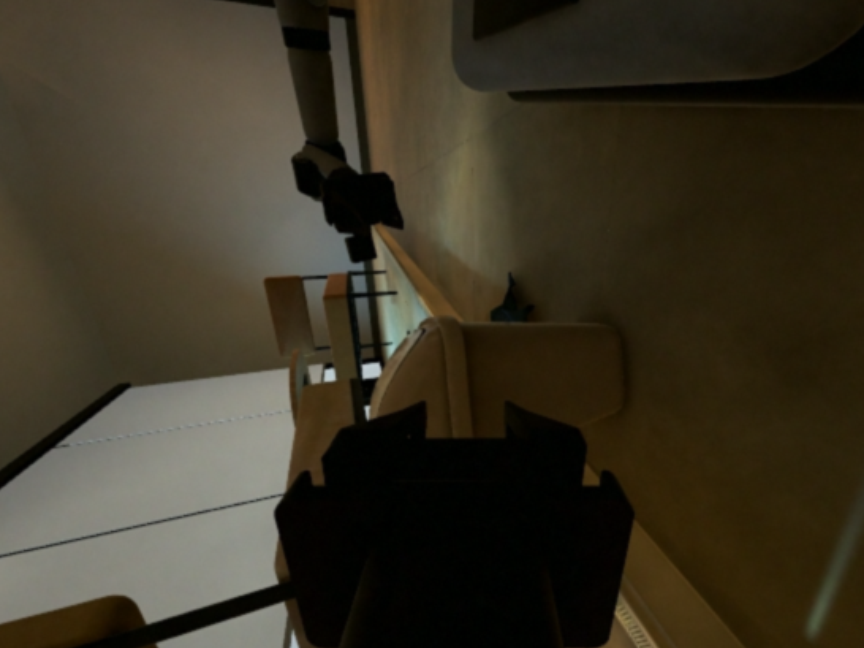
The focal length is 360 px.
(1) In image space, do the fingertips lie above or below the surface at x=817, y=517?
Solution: Above.
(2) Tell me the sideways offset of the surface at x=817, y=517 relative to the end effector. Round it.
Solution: 29 centimetres right.
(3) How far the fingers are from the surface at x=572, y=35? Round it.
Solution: Approx. 26 centimetres.
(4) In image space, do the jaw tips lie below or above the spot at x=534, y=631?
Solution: Above.
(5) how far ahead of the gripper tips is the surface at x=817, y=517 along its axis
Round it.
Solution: Approx. 5 centimetres.
